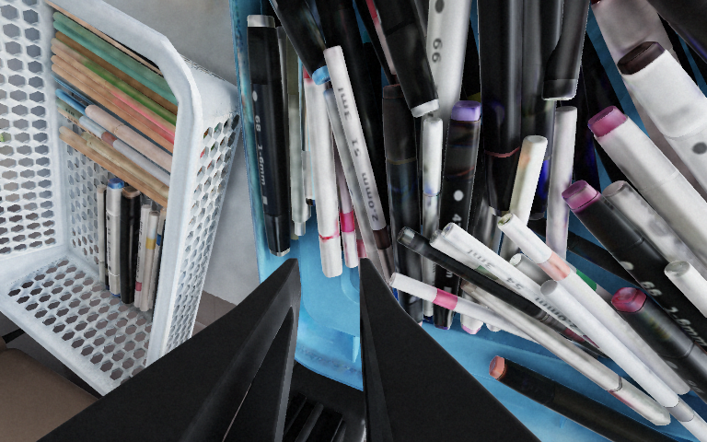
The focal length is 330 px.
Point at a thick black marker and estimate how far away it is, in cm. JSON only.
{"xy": [272, 154], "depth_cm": 21.1}
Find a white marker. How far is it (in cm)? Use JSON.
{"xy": [459, 235], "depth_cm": 15.8}
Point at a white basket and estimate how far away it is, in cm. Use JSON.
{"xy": [217, 97], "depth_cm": 19.8}
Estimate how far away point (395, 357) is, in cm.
5.3
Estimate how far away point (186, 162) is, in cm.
17.5
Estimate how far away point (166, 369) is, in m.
0.051
